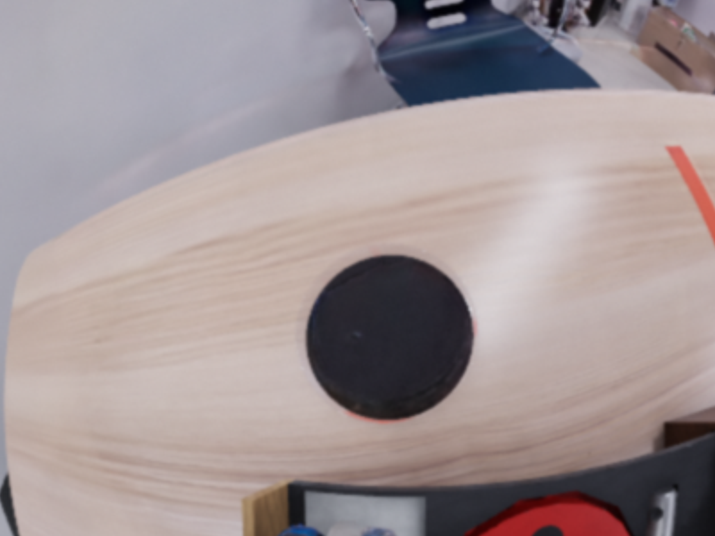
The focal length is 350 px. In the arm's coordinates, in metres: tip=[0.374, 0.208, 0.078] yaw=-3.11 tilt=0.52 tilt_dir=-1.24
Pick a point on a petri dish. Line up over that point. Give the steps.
Petri dish: at (353, 320)
Going straight down, the gripper lands at: (358, 501)
Offset right in the picture ≈ -0.012 m
Offset up in the picture ≈ 0.077 m
Picture right, in the arm's axes = (cos(yaw), sin(yaw)) = (cos(-3.11), sin(-3.11)) = (-1.000, -0.032)
Picture up, in the arm's axes = (-sin(yaw), cos(yaw)) = (0.032, -1.000)
Move = offset right × picture right + offset up × picture up = -0.012 × (-1.000, -0.032) + 0.077 × (0.032, -1.000) = (0.014, -0.077) m
Target = tip + move = (0.374, 0.208) + (0.014, -0.077) = (0.388, 0.131) m
Distance to move = √(0.014² + (-0.077)²) = 0.078 m
Lined up to begin with (within 0.02 m)? 0.078 ≥ 0.02, so no
